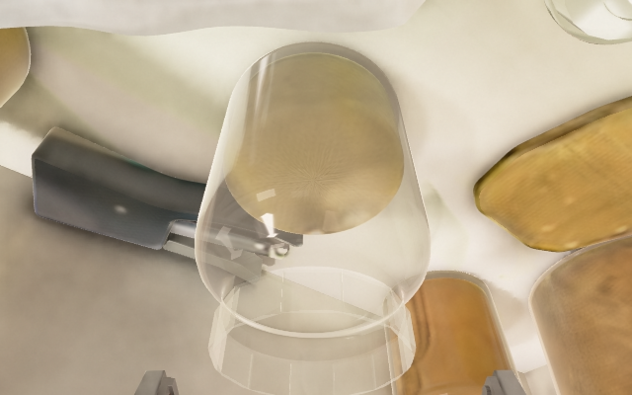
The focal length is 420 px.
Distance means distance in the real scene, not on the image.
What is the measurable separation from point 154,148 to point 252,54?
0.251 feet

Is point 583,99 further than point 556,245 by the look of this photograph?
No

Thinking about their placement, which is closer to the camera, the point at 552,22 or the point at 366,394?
the point at 552,22

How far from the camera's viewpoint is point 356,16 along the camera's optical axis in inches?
4.31

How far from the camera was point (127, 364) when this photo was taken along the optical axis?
20.6cm

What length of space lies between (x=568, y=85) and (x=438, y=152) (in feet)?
0.212

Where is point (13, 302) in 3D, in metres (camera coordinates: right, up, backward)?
(-0.138, -0.048, -0.193)

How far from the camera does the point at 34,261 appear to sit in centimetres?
20.9

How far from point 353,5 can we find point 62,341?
193mm

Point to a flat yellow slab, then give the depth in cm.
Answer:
[572,173], 22.3 cm

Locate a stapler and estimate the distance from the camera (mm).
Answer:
(112, 188), 208 mm

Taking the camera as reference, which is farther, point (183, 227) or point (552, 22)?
point (183, 227)

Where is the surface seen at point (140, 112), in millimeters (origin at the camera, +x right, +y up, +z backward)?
(-85, 41, -205)

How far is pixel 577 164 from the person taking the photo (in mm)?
218

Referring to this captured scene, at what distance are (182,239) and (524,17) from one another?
0.673ft

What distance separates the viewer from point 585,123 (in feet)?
0.659

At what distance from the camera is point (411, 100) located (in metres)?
0.200

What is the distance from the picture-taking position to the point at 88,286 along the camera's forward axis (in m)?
0.217

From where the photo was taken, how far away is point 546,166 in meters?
0.219
